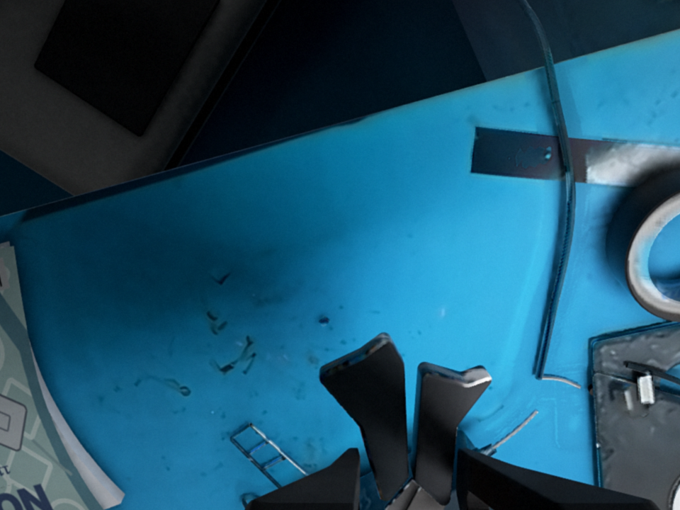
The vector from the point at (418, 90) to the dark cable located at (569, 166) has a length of seven hundred seventy-two millimetres.
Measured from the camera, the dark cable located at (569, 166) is two hundred seventeen millimetres away.
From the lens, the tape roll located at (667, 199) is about two hundred five millimetres away.
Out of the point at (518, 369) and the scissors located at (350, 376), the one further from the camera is the point at (518, 369).
